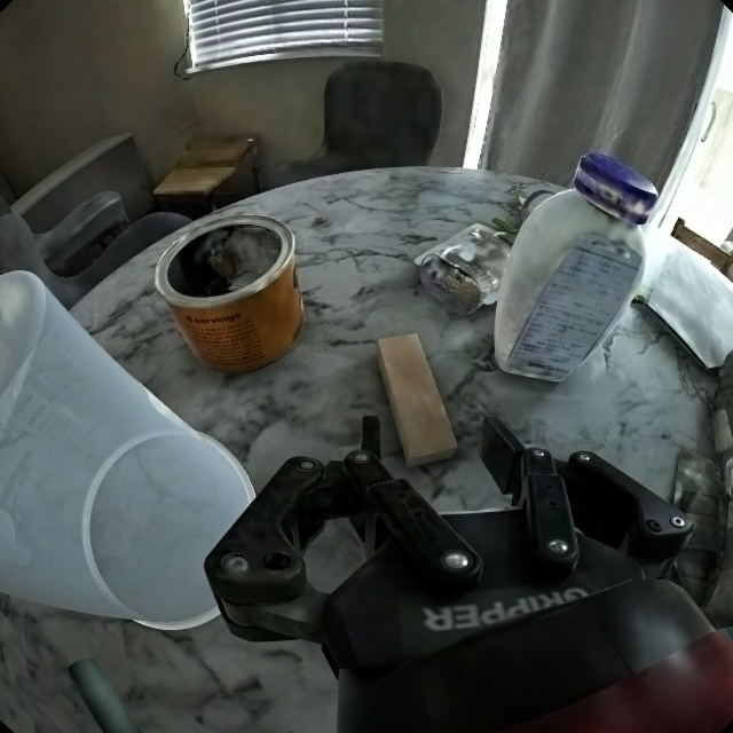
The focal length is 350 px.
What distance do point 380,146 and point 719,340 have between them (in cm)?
119.2

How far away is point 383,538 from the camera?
0.312ft

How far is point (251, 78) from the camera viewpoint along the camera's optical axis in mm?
1095

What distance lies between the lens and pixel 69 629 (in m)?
0.107

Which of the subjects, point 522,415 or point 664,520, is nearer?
point 664,520

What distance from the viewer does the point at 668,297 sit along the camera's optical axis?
0.800 feet

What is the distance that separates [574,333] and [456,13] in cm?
129.4

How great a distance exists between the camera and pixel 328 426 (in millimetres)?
191

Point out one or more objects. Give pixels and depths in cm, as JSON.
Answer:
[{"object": "orange-brown container", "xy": [234, 278], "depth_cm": 22.1}, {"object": "wooden block", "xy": [400, 355], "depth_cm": 20.0}, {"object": "wooden furniture", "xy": [202, 181], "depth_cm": 131.4}, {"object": "packet", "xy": [464, 284], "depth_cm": 23.8}, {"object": "flat white sheet", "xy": [679, 307], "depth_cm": 23.7}, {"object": "blue capped bottle", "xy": [575, 251], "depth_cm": 12.9}]

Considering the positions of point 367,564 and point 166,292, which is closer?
point 367,564

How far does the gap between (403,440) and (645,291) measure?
11.83 inches

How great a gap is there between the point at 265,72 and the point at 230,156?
1.430ft

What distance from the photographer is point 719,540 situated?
0.115 m

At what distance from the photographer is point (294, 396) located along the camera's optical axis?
7.92 inches

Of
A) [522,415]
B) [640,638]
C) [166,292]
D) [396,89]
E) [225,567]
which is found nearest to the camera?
[640,638]

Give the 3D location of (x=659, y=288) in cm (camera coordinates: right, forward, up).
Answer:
(28.6, 25.3, 7.7)

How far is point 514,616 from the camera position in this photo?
0.119 feet

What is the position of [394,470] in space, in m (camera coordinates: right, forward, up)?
(0.015, 0.177, -0.054)
